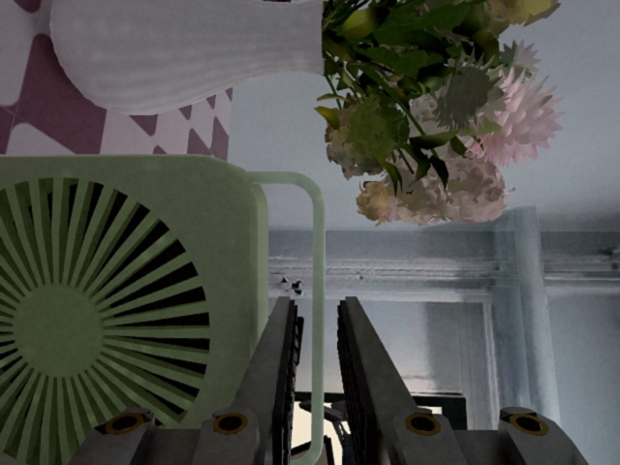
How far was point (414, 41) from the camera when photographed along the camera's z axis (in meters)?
0.24

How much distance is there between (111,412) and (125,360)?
0.070 feet

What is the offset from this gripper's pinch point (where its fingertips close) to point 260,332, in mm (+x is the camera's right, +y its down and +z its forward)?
(-23, 4, 7)

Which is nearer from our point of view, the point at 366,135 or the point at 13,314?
the point at 13,314

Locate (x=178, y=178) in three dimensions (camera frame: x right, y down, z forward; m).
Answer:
(-0.047, -0.019, 0.145)

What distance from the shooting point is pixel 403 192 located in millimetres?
325

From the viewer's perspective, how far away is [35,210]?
148 mm

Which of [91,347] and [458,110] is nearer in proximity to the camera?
[91,347]

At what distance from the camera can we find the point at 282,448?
82 millimetres

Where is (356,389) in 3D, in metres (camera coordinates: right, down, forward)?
(0.011, 0.037, 0.094)

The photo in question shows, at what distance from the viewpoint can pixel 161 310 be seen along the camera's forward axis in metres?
0.15

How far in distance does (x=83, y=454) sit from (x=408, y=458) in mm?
50

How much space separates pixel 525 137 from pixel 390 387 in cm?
23.9

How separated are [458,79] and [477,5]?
0.04m

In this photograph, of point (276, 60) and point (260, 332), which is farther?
point (276, 60)

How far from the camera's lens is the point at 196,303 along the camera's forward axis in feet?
0.48

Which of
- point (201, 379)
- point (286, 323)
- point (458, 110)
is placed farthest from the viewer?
point (458, 110)

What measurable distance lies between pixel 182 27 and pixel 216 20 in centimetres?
2.3

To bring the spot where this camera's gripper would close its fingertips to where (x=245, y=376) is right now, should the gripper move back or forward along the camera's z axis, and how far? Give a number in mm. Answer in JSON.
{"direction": "back", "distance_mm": 57}

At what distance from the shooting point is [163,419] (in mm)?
150

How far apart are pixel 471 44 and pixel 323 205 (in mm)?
183

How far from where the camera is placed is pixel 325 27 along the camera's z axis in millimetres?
299

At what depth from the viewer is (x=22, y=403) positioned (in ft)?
0.50

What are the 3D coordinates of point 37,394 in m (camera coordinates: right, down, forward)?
(-0.103, 0.061, 0.151)

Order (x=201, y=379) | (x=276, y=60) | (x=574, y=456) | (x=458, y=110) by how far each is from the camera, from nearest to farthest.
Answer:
1. (x=574, y=456)
2. (x=201, y=379)
3. (x=458, y=110)
4. (x=276, y=60)

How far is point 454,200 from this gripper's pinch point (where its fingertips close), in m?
0.18

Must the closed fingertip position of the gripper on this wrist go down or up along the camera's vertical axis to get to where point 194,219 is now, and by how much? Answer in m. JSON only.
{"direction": "up", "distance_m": 0.040}
